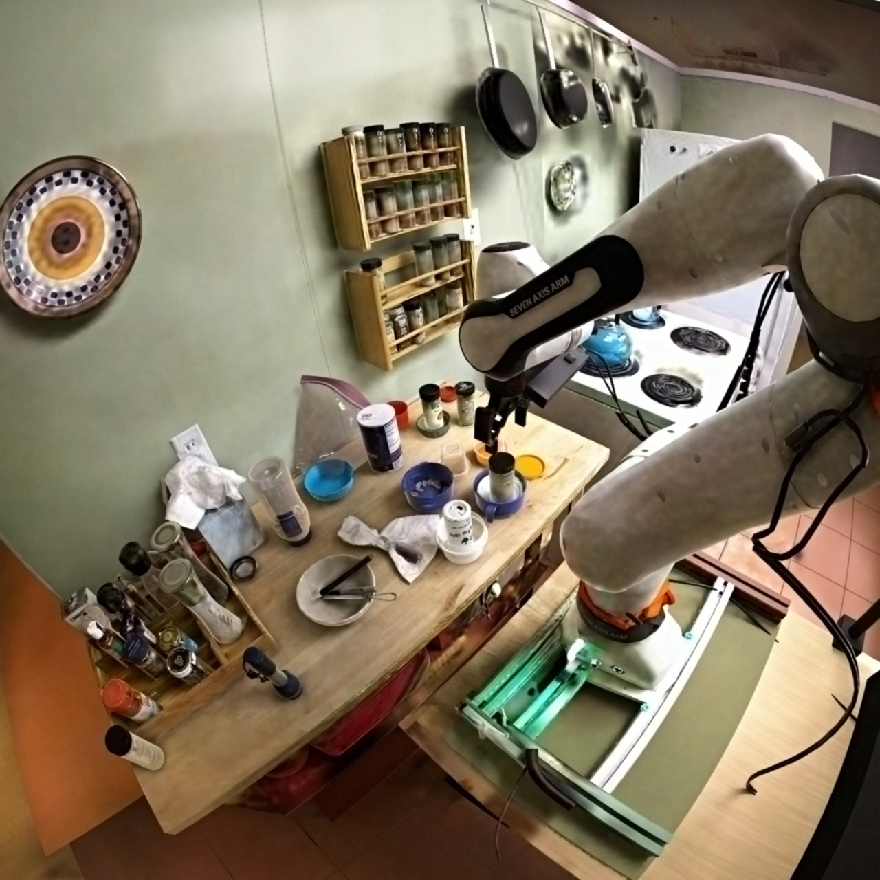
**gripper aperture needed for the blue plastic cup at (x=426, y=502)?**
106mm

**From where this photo was taken, how far away is the blue plastic cup at (x=426, y=502)?**
850mm

**Distance between the blue plastic cup at (x=426, y=502) and the white napkin at (x=423, y=544) please**
92mm

